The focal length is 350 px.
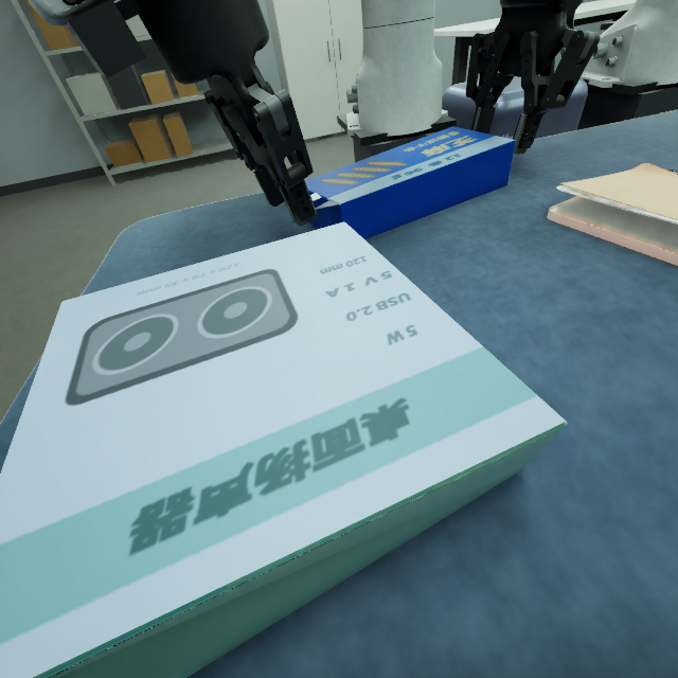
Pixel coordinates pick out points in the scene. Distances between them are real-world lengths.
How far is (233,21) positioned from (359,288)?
0.193 m

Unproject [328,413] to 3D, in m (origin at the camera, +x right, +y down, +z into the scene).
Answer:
(-0.003, 0.025, 0.115)

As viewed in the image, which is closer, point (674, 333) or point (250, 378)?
point (250, 378)

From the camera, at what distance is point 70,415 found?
0.128 meters

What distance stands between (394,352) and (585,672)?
0.399ft

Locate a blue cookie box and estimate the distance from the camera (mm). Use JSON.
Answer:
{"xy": [441, 179], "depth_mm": 347}

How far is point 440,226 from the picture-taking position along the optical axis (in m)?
0.347

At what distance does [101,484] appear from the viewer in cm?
10.6

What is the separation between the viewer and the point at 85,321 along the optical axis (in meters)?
0.170

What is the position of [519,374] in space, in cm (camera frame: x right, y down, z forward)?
(10.6, 2.1, 20.4)

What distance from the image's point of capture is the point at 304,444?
108 mm

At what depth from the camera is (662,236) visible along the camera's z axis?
273 mm

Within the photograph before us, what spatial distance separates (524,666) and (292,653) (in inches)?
3.14

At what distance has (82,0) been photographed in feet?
0.598

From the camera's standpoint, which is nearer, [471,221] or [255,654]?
[255,654]

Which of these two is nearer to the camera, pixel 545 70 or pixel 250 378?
pixel 250 378

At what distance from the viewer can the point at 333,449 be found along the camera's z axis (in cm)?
10.6

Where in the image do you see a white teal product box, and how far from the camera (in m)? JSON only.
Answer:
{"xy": [184, 485], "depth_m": 0.103}

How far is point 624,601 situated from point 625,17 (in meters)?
0.948

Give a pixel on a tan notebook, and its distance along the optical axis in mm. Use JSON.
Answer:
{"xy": [632, 198], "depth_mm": 287}
